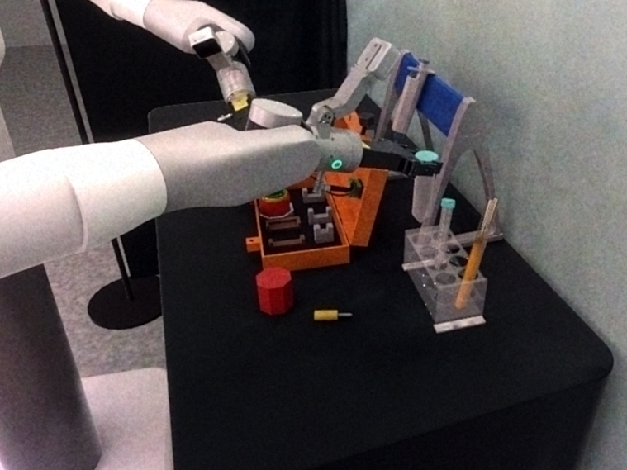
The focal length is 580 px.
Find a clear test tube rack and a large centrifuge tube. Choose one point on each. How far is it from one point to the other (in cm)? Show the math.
Clear test tube rack: at (442, 293), depth ≈ 82.0 cm
Large centrifuge tube: at (421, 201), depth ≈ 86.9 cm
Difference across the image ≈ 13.7 cm
Depth difference = 86.9 - 82.0 = 4.9 cm
Straight-line distance = sqrt(difference across the image^2 + depth difference^2) = sqrt(13.7^2 + 4.9^2) = 14.5 cm
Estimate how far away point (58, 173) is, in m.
0.464
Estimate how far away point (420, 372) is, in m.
0.786
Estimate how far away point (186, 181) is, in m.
0.549
